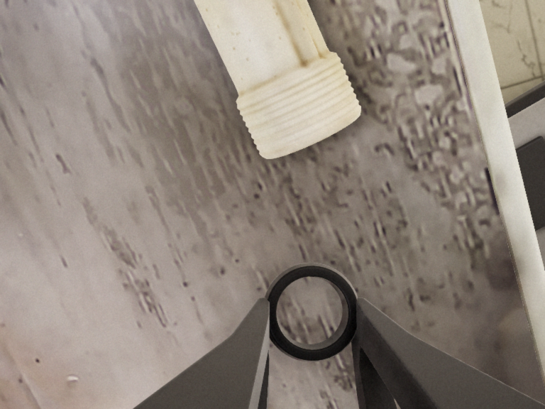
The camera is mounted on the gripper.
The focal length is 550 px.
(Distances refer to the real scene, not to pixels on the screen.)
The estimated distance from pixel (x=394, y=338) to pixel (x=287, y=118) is 5.8 cm.
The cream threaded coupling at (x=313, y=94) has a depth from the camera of 13.6 cm.
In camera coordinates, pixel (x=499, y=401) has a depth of 8.7 cm.
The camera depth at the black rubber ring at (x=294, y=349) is 14.7 cm.
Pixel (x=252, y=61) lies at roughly 13.6 cm from the camera.
